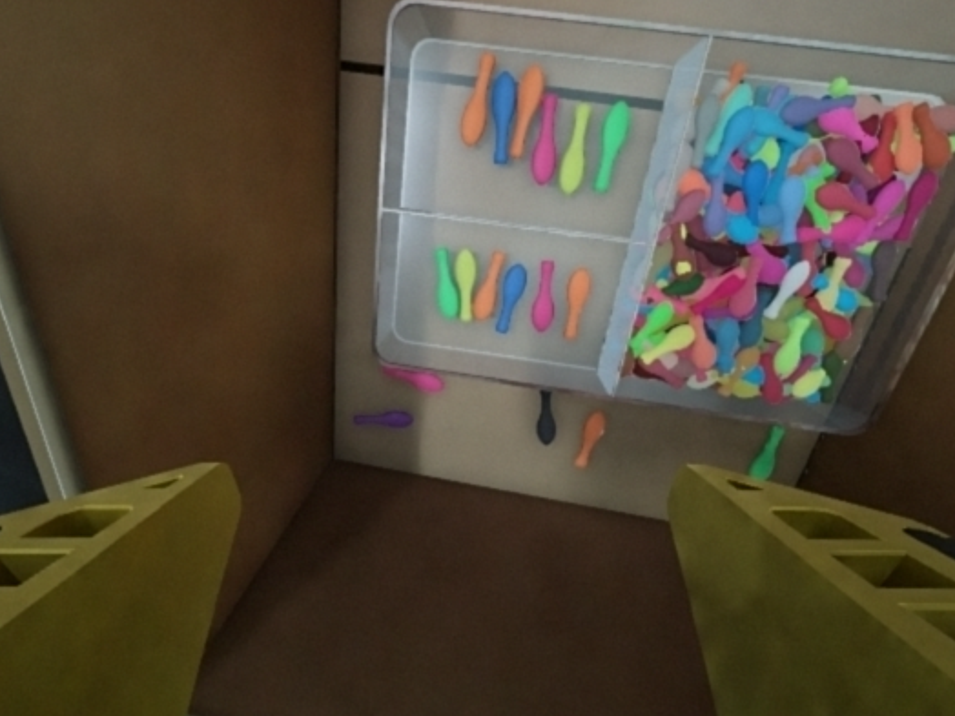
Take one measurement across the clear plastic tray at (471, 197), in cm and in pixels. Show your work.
Physical size ≈ 20.2 cm
Edge pixels: (680, 409), (721, 31)
Size in the image = √((721 − 680)² + (409 − 31)²) = 380 px
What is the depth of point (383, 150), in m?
0.24
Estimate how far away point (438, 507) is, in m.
0.34
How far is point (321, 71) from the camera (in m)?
0.26
